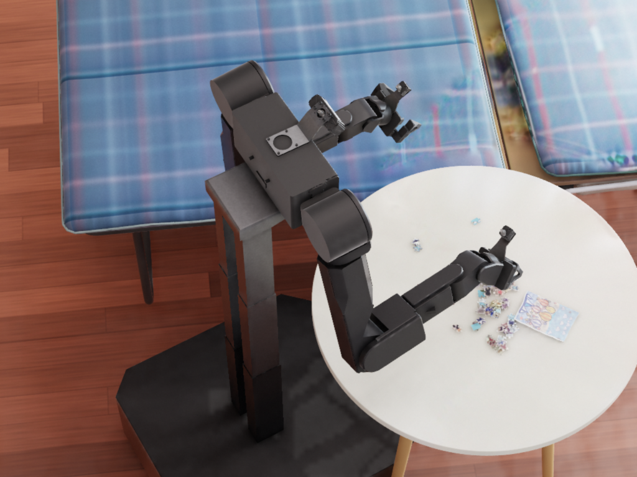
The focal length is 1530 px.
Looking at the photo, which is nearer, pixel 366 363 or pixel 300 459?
pixel 366 363

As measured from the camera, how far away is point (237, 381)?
392.3cm

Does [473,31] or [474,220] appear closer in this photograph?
[474,220]

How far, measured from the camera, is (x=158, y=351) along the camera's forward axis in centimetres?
447.0

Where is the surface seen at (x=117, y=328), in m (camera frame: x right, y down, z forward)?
(-0.593, 0.265, 4.514)

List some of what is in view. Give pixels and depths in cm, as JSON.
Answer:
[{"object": "printed puzzle picture card", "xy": [544, 316], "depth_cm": 364.2}]

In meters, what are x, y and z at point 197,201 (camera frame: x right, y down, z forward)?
(-0.315, -0.096, 3.986)

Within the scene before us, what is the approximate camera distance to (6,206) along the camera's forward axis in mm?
4762

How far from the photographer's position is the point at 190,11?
435.2 cm

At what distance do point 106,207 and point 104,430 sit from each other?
719mm

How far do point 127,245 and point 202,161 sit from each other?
2.353 ft

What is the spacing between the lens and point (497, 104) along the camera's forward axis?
4270mm

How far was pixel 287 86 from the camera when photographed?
4.195 metres

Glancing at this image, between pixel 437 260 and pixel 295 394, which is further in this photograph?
pixel 295 394

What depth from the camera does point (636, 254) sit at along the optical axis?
465.5 centimetres

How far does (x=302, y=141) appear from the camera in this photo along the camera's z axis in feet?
10.439

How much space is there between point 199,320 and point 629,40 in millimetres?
1481

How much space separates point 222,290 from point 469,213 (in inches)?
25.92
